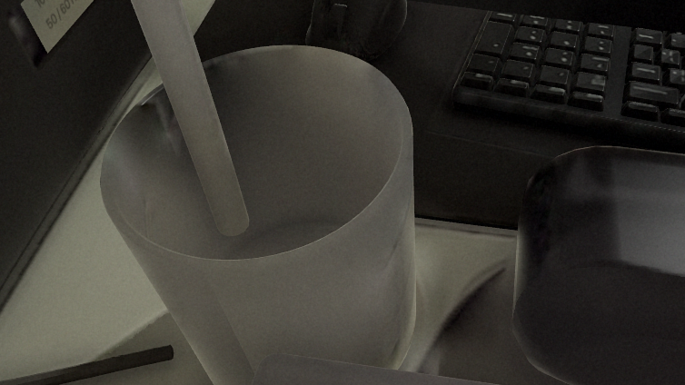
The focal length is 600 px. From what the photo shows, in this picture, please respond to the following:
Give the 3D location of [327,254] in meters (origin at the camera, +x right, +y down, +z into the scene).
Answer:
(-0.004, 0.015, 0.143)

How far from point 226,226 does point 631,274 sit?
0.140 m

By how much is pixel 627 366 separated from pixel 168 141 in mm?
165

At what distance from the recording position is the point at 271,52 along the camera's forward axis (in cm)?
19.9

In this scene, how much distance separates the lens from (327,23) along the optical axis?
34.5 centimetres

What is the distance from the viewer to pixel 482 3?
0.167m

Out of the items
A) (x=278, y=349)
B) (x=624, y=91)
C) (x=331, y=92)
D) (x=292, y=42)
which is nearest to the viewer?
(x=278, y=349)

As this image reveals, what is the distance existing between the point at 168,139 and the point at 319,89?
0.052m

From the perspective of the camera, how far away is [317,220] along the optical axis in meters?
0.264

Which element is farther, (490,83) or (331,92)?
(490,83)

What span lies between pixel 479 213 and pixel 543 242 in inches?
3.10

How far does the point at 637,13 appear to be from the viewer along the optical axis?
150mm

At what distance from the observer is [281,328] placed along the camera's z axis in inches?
6.37

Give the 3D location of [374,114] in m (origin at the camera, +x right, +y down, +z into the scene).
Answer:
(0.011, -0.025, 0.195)

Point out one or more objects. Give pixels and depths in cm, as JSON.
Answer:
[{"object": "dark cable", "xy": [155, 353], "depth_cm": 23.4}]

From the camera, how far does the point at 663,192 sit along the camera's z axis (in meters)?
0.187

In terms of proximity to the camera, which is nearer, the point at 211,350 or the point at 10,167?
the point at 211,350

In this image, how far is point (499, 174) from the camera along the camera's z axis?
0.284 m
